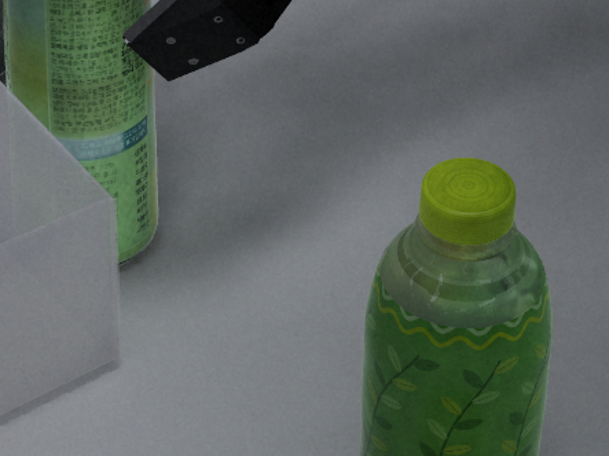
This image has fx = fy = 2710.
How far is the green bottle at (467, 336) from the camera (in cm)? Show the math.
True size ≈ 6.0 cm
Opposite edges: (364, 333), (552, 339)
Size in the image = √((552 - 364)² + (339 - 333)²) = 188 px
Distance from the camera = focal length · true size / size in the image = 2710 · 6.0 / 188 = 86.5 cm
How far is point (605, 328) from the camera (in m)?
1.01
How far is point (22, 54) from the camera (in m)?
0.99
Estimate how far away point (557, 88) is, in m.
1.13
